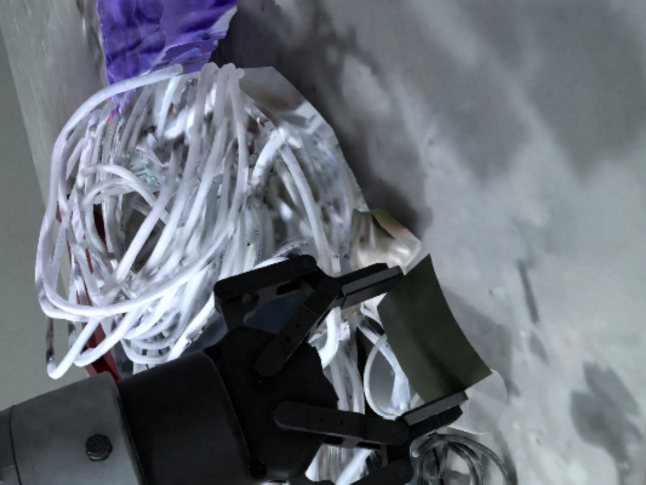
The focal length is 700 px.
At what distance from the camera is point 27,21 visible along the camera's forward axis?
1.922 metres

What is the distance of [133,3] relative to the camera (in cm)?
68.6

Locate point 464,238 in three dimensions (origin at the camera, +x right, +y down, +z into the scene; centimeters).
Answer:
(11.2, -0.3, 55.5)

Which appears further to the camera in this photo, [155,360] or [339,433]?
[155,360]

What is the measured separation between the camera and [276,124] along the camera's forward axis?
660 mm

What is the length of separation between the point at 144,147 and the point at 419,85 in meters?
0.354

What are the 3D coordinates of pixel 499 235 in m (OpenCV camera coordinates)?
(0.131, -0.005, 0.521)

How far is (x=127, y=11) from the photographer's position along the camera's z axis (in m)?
0.689

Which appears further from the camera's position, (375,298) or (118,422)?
(375,298)

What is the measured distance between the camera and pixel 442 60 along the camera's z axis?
0.533 m

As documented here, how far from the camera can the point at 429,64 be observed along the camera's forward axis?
54.7 cm

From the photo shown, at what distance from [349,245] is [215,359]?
0.897 ft

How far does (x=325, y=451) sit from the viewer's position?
2.102 ft

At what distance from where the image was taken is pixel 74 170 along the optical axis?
5.906ft

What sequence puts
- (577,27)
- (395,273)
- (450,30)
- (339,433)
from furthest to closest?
(450,30) > (577,27) > (395,273) > (339,433)

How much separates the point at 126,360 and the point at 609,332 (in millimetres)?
803

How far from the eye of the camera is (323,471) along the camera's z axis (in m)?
0.640

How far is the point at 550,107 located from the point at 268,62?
395 millimetres

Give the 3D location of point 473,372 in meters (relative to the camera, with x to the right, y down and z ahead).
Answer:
(0.078, 0.068, 0.367)

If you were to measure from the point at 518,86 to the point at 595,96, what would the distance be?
0.062 m

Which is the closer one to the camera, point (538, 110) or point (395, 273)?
point (395, 273)

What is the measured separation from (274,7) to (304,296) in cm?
33.9

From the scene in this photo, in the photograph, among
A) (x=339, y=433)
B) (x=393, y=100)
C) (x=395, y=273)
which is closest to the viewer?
(x=339, y=433)
